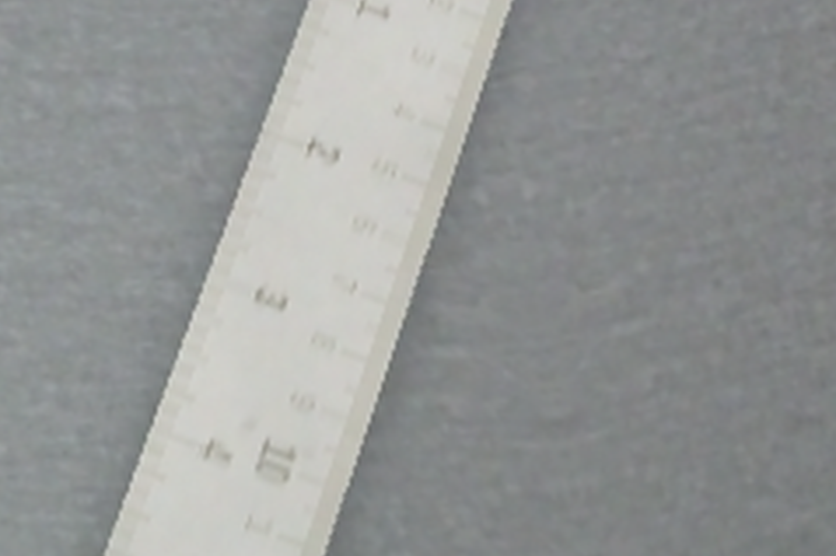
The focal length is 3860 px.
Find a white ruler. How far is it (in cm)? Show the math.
Location: (372, 61)
Edge pixels: (214, 255), (401, 324)
Span in the image = √((401 - 214)² + (324 - 255)²) = 199 px
Actual span ≈ 3.0 cm
Distance from the camera = focal length × actual span / span in the image = 3860 × 3.0 / 199 = 58.2 cm
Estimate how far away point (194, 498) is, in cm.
55.4
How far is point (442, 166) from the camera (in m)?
0.586
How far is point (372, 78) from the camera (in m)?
0.591
